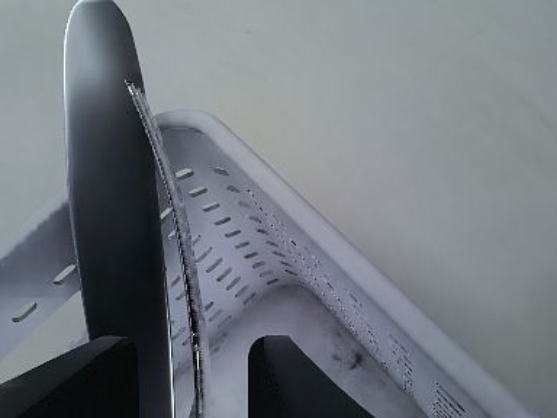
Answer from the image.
dist the surface at x=22, y=158 to the surface at x=467, y=67	219 millimetres
range to the surface at x=205, y=382	76 millimetres
real distance the surface at x=337, y=183 to the silver fork seen at x=203, y=369	114 millimetres
measured distance the surface at x=205, y=382 to the surface at x=306, y=195	111 millimetres
the surface at x=337, y=183 depth value	178 millimetres
the surface at x=467, y=67 depth	183 millimetres
